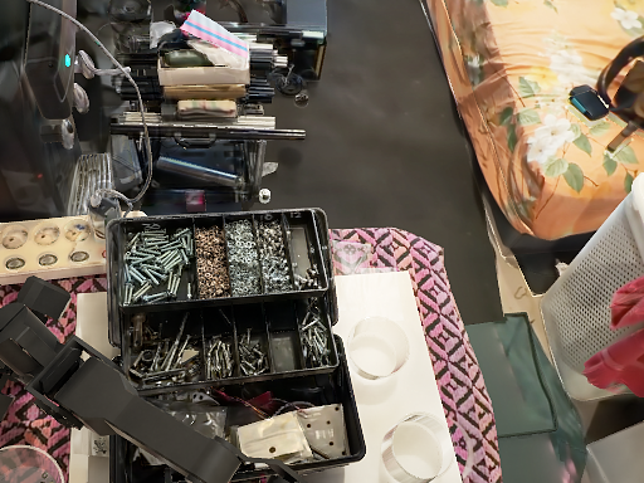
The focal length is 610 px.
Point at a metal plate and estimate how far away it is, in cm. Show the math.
Position in the image: (330, 419)
Edges: (316, 407), (323, 452)
Size in the image = √((323 - 316)² + (452 - 407)²) = 46 px
Physical size ≈ 6.0 cm
Depth = focal length × physical size / size in the image = 610 × 6.0 / 46 = 79.6 cm
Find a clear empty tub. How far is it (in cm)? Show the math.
Position in the image: (376, 354)
Edges: (347, 348), (409, 348)
Size in the image = 409 - 347 = 62 px
Physical size ≈ 9.7 cm
Depth = focal length × physical size / size in the image = 610 × 9.7 / 62 = 95.4 cm
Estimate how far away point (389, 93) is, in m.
2.28
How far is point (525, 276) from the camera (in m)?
1.97
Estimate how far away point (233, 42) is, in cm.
157.8
